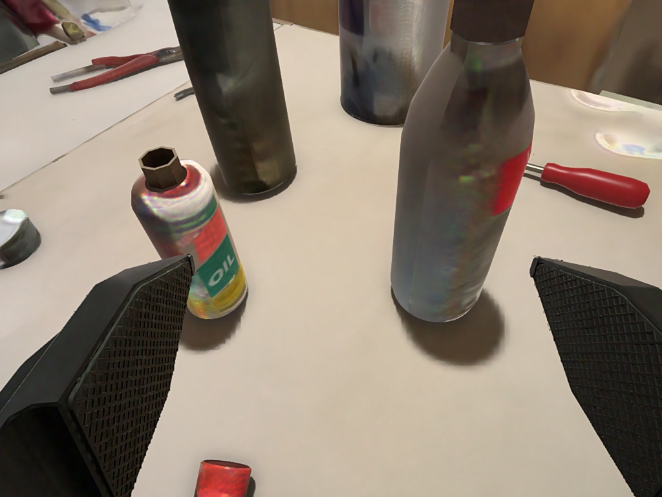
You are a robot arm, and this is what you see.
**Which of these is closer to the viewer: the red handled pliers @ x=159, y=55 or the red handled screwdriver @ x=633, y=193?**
the red handled screwdriver

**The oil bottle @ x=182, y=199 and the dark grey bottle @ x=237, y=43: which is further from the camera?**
the dark grey bottle

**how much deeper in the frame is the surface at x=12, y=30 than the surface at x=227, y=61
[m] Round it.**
0.30 meters

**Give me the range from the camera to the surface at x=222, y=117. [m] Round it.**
0.32 meters

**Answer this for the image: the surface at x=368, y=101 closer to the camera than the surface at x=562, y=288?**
no

